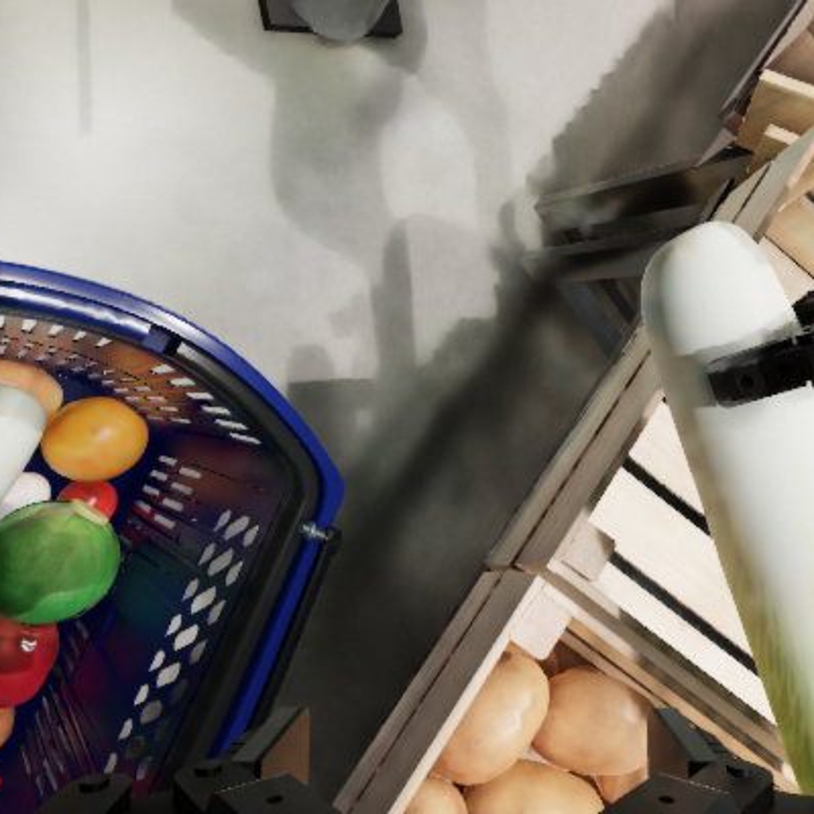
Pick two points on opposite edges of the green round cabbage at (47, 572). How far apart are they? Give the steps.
Physical size ≈ 10.1 cm
Edge pixels: (40, 501), (52, 622)
Apparent size = √((52 - 40)² + (622 - 501)²) = 122 px
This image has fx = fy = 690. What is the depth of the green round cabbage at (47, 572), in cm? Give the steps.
Depth = focal length × physical size / apparent size = 690 × 10.1 / 122 = 57.1 cm
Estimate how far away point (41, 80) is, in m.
0.655
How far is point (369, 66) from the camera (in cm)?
85.5
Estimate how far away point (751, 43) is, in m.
1.325
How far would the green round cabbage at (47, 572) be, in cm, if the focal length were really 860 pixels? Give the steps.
Depth = focal length × physical size / apparent size = 860 × 10.1 / 122 = 71.2 cm
